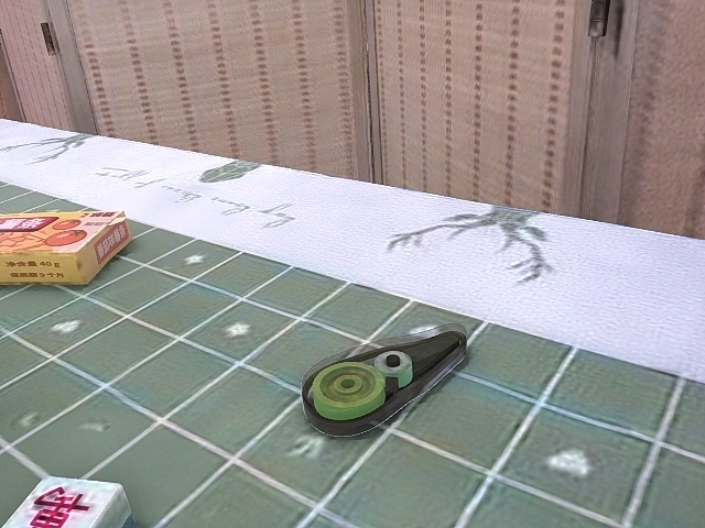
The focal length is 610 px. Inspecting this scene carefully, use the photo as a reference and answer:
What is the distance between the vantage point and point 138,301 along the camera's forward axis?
1.249ft

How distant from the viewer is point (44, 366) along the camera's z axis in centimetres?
32.6

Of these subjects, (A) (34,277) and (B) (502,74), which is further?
(B) (502,74)

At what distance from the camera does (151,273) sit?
16.32 inches

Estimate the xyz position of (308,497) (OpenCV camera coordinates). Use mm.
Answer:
(-17, 89, 234)

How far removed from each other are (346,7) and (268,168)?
1.342ft

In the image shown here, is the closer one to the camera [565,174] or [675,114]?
[675,114]

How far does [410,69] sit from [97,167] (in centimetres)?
41.3

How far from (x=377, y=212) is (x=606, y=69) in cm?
22.7

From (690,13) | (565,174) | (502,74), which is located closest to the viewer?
(690,13)

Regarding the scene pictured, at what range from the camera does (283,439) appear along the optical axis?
0.263 metres

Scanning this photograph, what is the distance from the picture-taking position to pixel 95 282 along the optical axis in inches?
16.12

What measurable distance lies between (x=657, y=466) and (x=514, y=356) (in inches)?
3.27

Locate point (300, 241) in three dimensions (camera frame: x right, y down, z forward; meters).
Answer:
(-0.038, -0.016, 0.442)

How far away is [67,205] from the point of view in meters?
0.550

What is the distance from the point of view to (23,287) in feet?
1.347

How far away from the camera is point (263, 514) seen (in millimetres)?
228
